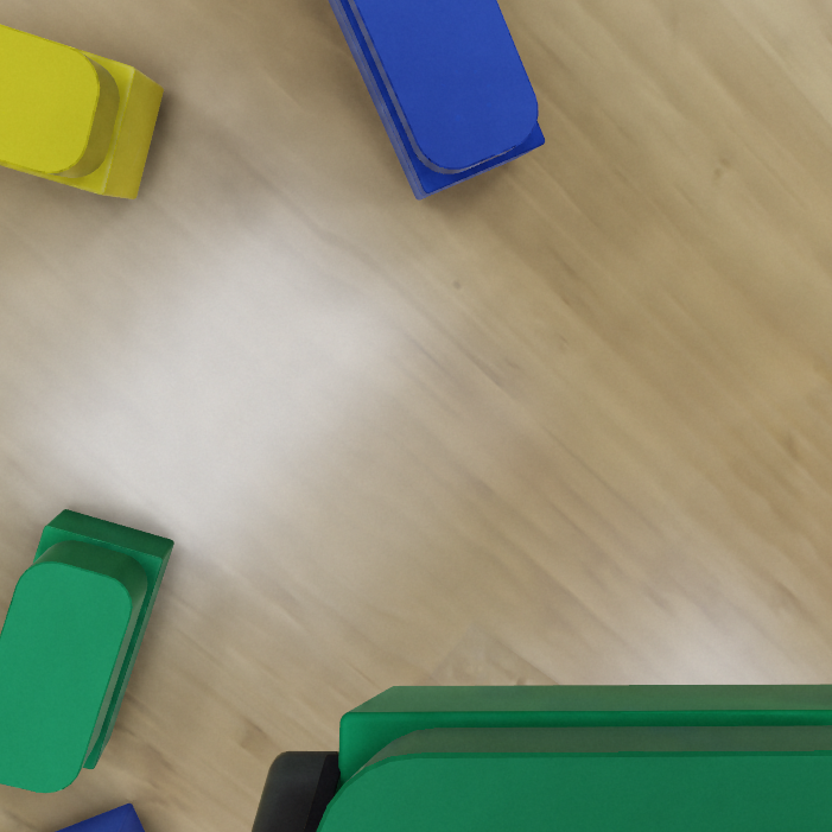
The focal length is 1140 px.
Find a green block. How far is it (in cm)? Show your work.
Position in the image: (86, 655)
Edge pixels: (21, 789), (109, 521)
Apparent size = sqrt((109 - 21)**2 + (789 - 521)**2) = 282 px
Actual size ~ 7.1 cm
Depth = focal length * actual size / apparent size = 1140 * 7.1 / 282 = 28.7 cm
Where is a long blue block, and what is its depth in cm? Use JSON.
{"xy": [437, 89], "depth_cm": 24.3}
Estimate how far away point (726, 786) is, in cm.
9.9
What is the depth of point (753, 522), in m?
0.36
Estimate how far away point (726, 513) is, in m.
0.35
